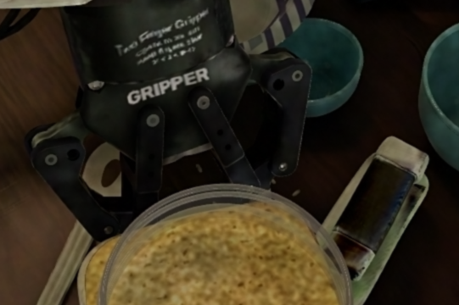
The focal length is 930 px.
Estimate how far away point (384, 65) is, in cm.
57.4
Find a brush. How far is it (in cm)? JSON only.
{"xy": [362, 246], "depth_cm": 43.8}
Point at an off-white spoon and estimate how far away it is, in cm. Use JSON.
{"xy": [58, 284], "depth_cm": 49.2}
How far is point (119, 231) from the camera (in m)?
0.452
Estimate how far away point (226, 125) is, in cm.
43.5
